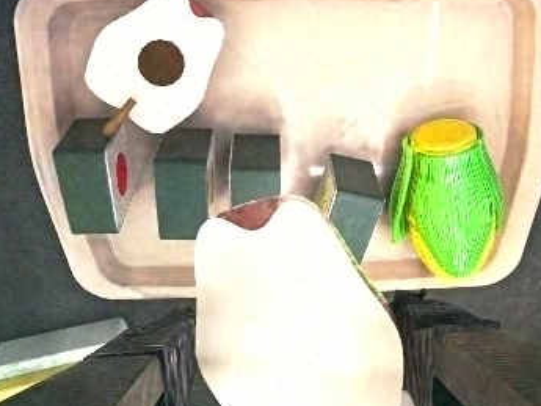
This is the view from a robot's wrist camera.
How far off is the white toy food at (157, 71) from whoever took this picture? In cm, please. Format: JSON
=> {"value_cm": 25.2}
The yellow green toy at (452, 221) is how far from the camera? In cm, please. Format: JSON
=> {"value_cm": 26.2}
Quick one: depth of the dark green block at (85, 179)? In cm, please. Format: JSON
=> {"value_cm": 25.7}
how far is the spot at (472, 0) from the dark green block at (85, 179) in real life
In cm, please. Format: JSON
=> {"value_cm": 17.0}
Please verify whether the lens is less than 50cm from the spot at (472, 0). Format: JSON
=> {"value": true}
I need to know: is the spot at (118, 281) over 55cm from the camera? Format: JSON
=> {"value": false}
